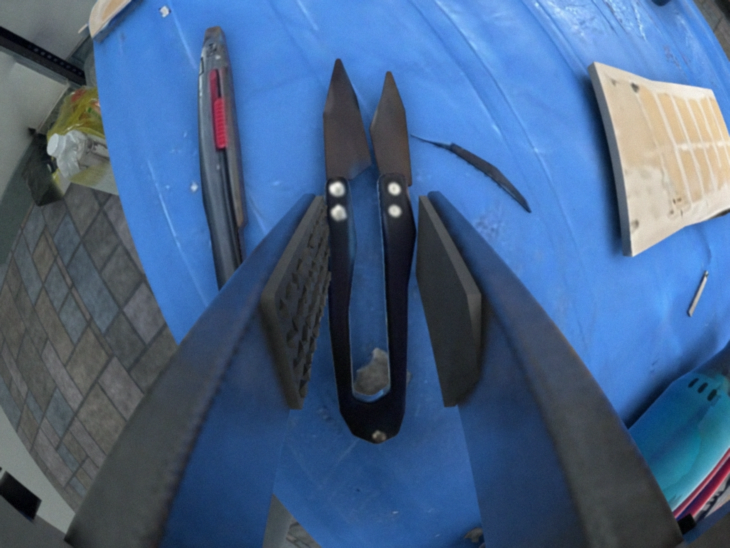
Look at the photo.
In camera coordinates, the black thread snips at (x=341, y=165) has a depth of 0.090 m.
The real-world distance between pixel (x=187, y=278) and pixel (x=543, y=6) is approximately 0.201 m.
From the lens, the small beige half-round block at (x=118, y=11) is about 0.096 m away.
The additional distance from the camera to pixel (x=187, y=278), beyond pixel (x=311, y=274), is 0.049 m.
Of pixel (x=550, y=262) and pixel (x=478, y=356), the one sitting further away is pixel (x=550, y=262).
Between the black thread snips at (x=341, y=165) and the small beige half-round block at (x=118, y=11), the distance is 0.171 m.
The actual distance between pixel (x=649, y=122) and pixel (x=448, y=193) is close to 0.103 m.
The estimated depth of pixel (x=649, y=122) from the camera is 0.089 m.
